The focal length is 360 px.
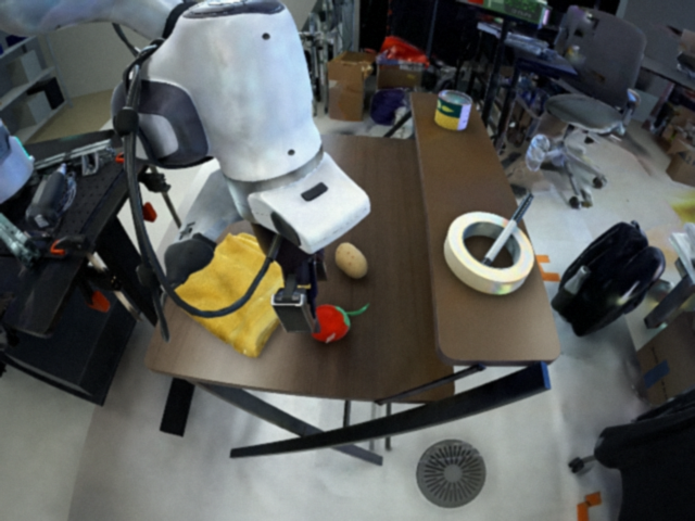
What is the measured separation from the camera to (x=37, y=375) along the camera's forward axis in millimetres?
933

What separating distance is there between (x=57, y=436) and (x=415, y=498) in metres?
1.31

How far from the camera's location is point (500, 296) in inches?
15.41

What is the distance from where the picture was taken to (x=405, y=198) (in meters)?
0.69

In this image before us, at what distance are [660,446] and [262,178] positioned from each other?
1047 mm

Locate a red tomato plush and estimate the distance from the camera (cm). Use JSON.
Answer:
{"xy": [335, 319], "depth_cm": 46.6}

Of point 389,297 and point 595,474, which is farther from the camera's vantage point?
point 595,474

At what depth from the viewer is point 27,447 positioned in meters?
0.88

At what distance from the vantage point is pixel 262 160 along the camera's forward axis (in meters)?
0.25

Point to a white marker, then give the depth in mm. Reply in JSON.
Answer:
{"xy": [503, 236], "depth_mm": 414}

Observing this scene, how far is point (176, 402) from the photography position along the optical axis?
1.02 metres

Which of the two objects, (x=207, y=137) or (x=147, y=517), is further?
(x=147, y=517)

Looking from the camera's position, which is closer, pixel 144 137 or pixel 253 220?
pixel 144 137

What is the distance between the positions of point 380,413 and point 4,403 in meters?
1.61

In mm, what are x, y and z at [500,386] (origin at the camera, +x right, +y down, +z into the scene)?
(171, 142, 363)

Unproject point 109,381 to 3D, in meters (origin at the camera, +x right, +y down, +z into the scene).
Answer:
(-0.782, 0.397, 0.958)

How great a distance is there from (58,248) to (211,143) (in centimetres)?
47.7

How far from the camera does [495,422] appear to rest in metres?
1.06

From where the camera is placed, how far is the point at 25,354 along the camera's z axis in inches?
34.52

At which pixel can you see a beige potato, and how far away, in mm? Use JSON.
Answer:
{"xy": [353, 261], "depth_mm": 548}
